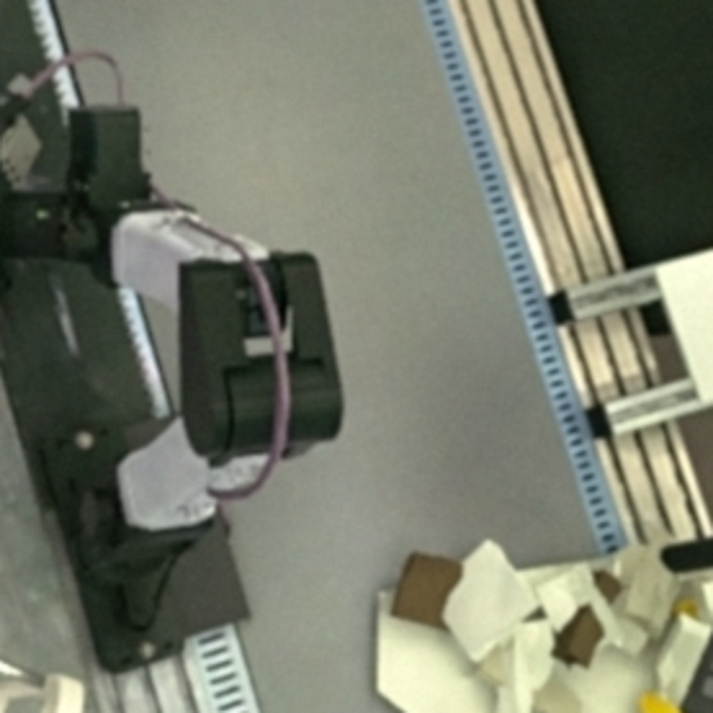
How far apart are the spot at (678, 109) and the spot at (593, 534) in real space, point to point in meters? A rough figure will do. Reply in plain English. -> Somewhere around 0.6 m.
What's the straight distance from the spot at (181, 39) over to the spot at (673, 374) in meters? A rough figure will do. Reply in plain English. -> I get 1.2 m.
Determine whether the spot at (593, 534) is located at a distance greater than 1.3 m from the camera. -> Yes
Calculate the distance from the spot at (284, 114) to the spot at (642, 420). (Unit: meters) A rough figure will do. Reply in plain English. -> 0.4 m
The spot at (181, 39) and the spot at (678, 109): which is further from the camera? Reply in plain English. -> Farther: the spot at (678, 109)
